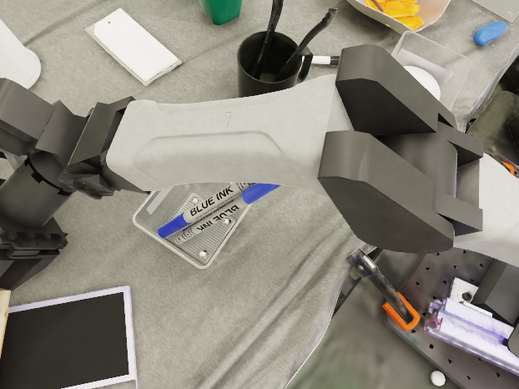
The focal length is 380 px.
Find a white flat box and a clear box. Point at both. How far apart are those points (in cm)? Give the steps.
White flat box: at (155, 56), depth ≈ 58.2 cm
Clear box: at (442, 65), depth ≈ 54.8 cm
Difference across the image ≈ 42.5 cm
Depth difference = 58.2 - 54.8 = 3.4 cm
Straight-line distance = √(difference across the image² + depth difference²) = √(42.5² + 3.4²) = 42.6 cm
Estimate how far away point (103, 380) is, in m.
0.420
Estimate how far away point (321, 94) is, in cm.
22.6
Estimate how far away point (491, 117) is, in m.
0.593
